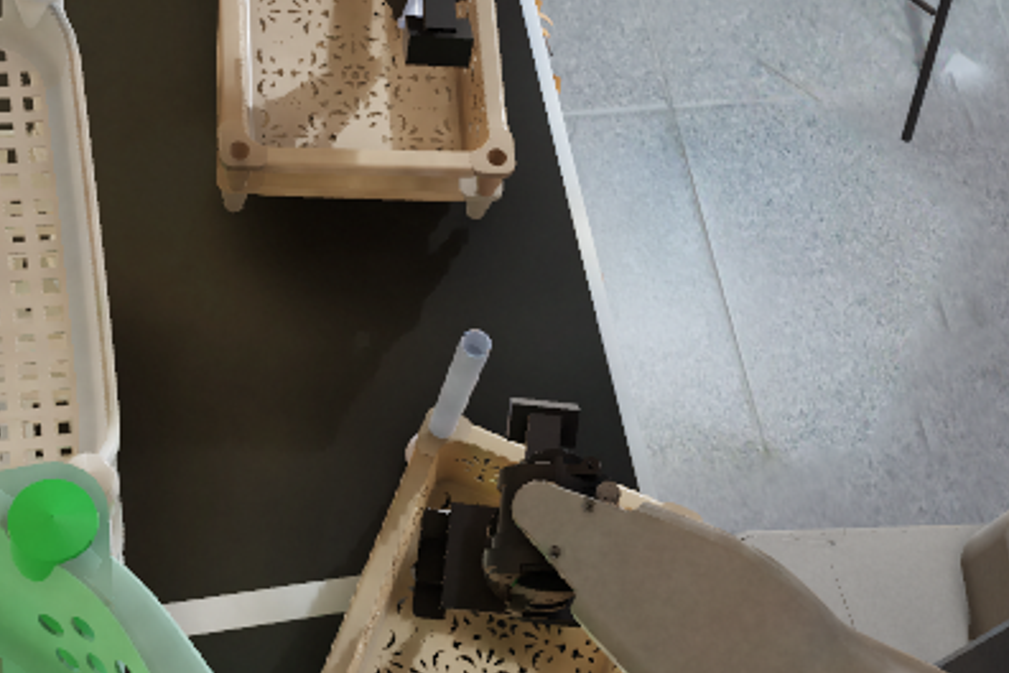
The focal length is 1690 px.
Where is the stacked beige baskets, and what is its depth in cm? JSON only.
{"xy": [365, 154], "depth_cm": 113.9}
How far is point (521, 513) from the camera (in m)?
0.868
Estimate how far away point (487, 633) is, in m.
1.126
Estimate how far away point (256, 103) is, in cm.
119.4
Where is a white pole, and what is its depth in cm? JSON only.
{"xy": [475, 340], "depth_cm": 101.0}
